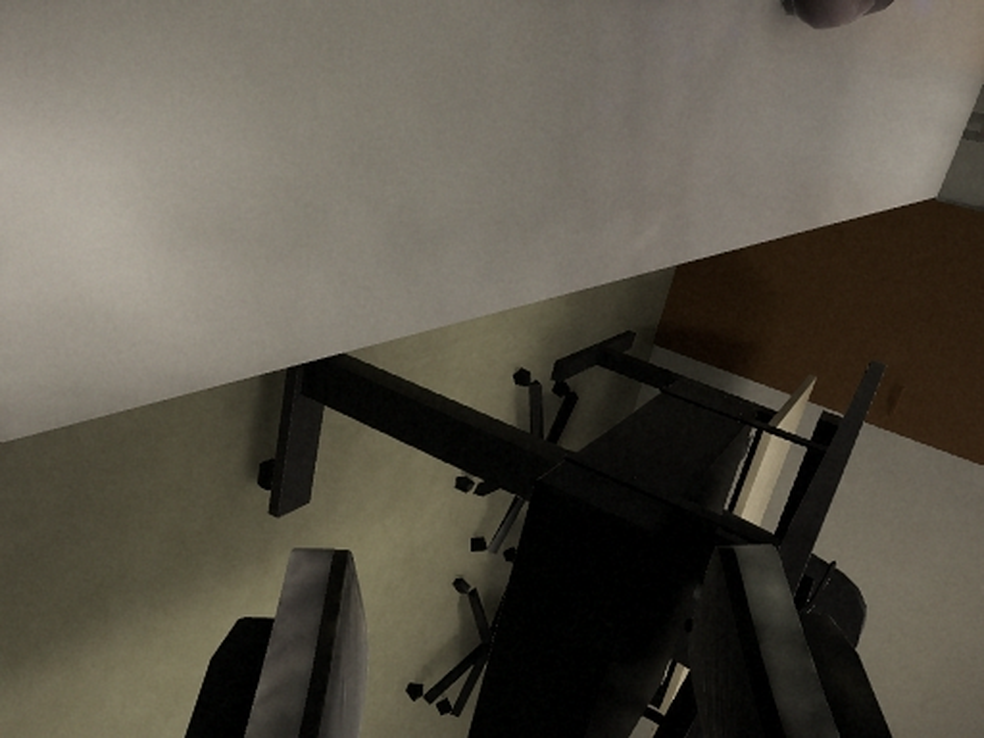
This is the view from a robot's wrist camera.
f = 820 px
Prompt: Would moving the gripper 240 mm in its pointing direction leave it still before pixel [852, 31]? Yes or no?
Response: No.

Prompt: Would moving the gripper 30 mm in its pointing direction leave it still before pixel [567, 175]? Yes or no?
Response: No.

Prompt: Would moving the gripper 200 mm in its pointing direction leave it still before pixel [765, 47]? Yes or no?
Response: No.

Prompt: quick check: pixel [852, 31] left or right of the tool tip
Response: Right, as far as I can tell.

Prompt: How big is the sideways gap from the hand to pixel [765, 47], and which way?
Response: Roughly 4.1 cm right.

